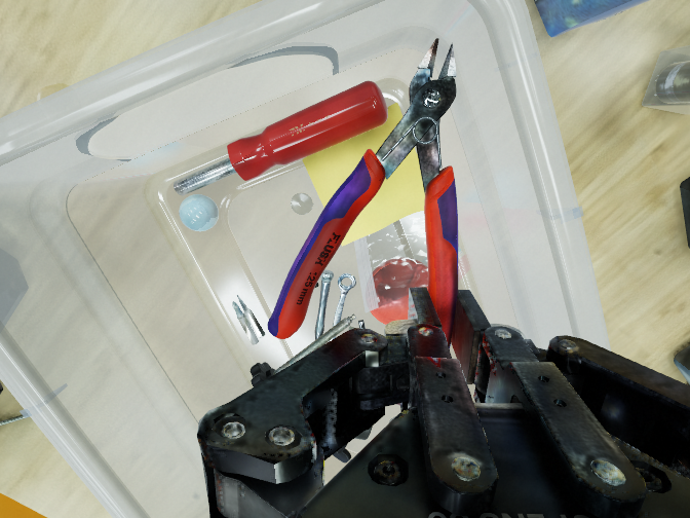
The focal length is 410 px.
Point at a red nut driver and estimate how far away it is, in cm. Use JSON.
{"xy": [313, 121], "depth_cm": 25.8}
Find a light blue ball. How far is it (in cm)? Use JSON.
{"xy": [192, 212], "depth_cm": 28.3}
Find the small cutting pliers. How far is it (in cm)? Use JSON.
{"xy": [439, 195], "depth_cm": 14.6}
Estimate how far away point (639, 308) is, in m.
0.349
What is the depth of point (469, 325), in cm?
14.2
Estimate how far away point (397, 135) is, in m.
0.141
